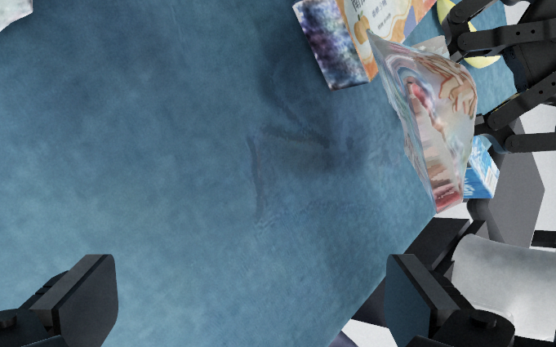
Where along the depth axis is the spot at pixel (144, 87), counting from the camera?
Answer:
~34.8 centimetres
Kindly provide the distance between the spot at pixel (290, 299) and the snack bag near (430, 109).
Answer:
~26.9 centimetres
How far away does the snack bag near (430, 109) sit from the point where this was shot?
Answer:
~24.4 centimetres
